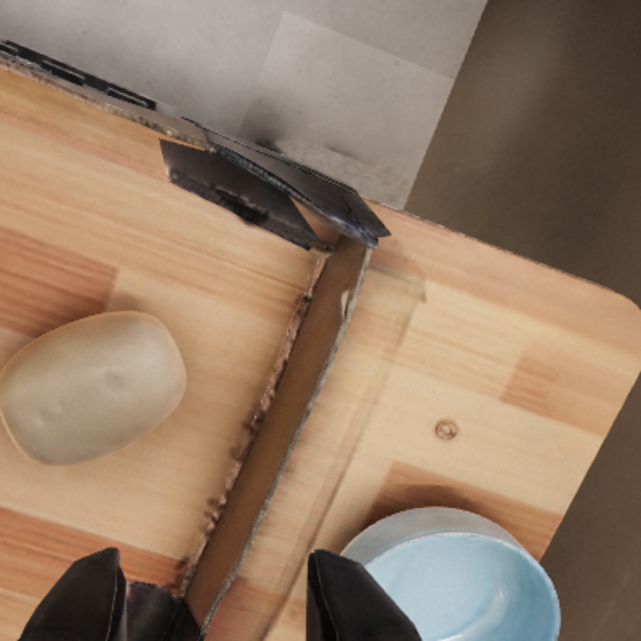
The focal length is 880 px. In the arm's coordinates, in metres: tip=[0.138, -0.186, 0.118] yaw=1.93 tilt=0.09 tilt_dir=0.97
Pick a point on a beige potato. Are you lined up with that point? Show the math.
Beige potato: pixel (135, 372)
Going straight down, the gripper lands at: (196, 417)
Error right in the picture ≈ -0.019 m
Error up in the picture ≈ 0.030 m
Picture right, in the arm's axes = (cos(yaw), sin(yaw)) = (cos(1.93), sin(1.93)) = (-0.352, 0.936)
Picture up, in the arm's axes = (-sin(yaw), cos(yaw)) = (-0.936, -0.352)
Move = error right × picture right + error up × picture up = -0.019 × (-0.352, 0.936) + 0.030 × (-0.936, -0.352) = (-0.021, -0.028) m
New position = tip + move = (0.138, -0.186) + (-0.021, -0.028) = (0.117, -0.214) m
Length of the move = √((-0.021)² + (-0.028)²) = 0.035 m
Lined up (within 0.02 m)? 0.035 ≥ 0.02, so no
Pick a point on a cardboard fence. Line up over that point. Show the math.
Cardboard fence: pixel (215, 564)
Going straight down, the gripper lands at: (196, 417)
Error right in the picture ≈ 0.006 m
Error up in the picture ≈ -0.046 m
Picture right, in the arm's axes = (cos(yaw), sin(yaw)) = (cos(1.93), sin(1.93)) = (-0.352, 0.936)
Picture up, in the arm's axes = (-sin(yaw), cos(yaw)) = (-0.936, -0.352)
Move = error right × picture right + error up × picture up = 0.006 × (-0.352, 0.936) + (-0.046) × (-0.936, -0.352) = (0.041, 0.022) m
New position = tip + move = (0.138, -0.186) + (0.041, 0.022) = (0.179, -0.164) m
Length of the move = √(0.041² + 0.022²) = 0.047 m
Already lined up (within 0.02 m)? 0.047 ≥ 0.02, so no
